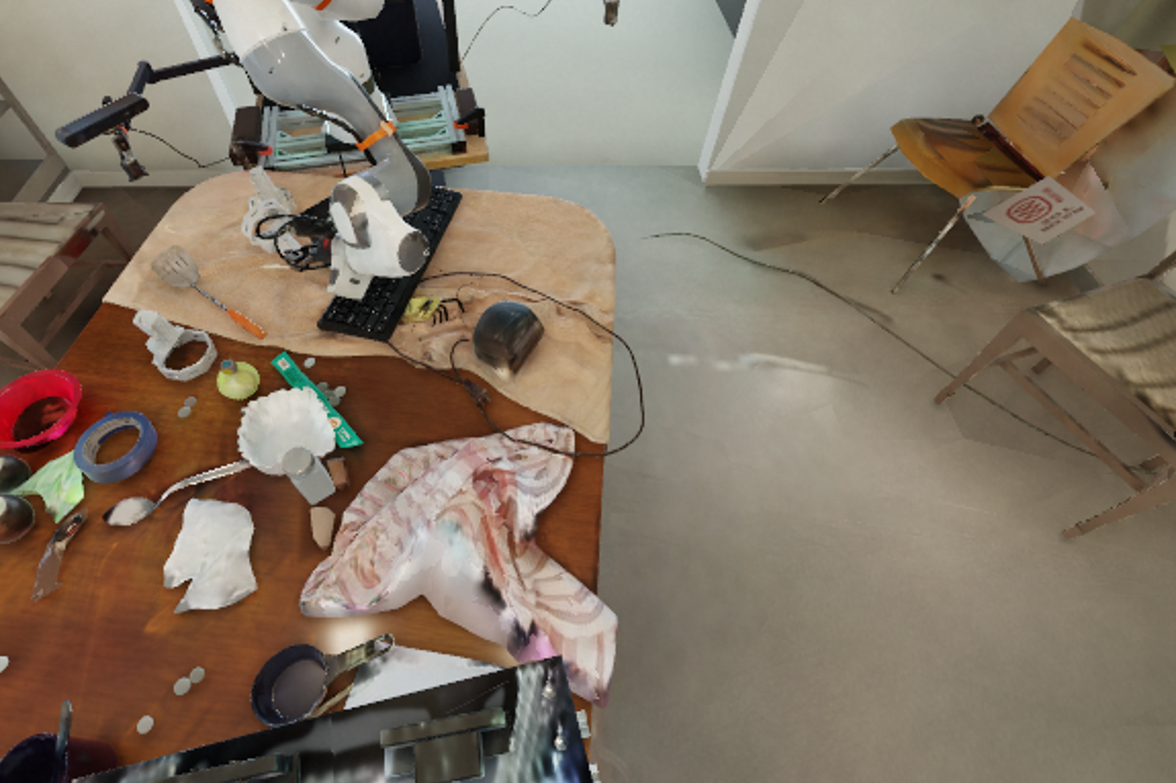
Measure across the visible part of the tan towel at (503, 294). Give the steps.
Real size ≈ 40.7 cm
Endpoints: (429, 265), (613, 337)
Apparent size = √((613 − 429)² + (337 − 265)²) = 198 px
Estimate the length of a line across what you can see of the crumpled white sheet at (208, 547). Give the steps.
Real size ≈ 15.5 cm
Endpoints: (205, 500), (212, 609)
Apparent size = √((212 − 205)² + (609 − 500)²) = 109 px
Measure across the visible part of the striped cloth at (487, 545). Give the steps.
Real size ≈ 30.8 cm
Endpoints: (462, 625), (525, 425)
Apparent size = √((525 − 462)² + (625 − 425)²) = 210 px
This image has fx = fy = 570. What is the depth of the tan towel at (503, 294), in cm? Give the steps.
Depth = focal length × real size / apparent size = 570 × 40.7 / 198 = 117.2 cm
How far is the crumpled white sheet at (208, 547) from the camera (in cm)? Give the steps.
Depth = focal length × real size / apparent size = 570 × 15.5 / 109 = 81.1 cm
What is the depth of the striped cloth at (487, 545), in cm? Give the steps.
Depth = focal length × real size / apparent size = 570 × 30.8 / 210 = 83.6 cm
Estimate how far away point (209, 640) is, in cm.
77.6
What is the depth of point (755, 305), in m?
2.167
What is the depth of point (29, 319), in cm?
207.6
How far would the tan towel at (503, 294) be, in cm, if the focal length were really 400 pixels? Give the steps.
Depth = focal length × real size / apparent size = 400 × 40.7 / 198 = 82.2 cm
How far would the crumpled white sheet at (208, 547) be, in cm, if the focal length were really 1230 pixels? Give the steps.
Depth = focal length × real size / apparent size = 1230 × 15.5 / 109 = 174.9 cm
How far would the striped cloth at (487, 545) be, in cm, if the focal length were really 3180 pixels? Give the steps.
Depth = focal length × real size / apparent size = 3180 × 30.8 / 210 = 466.4 cm
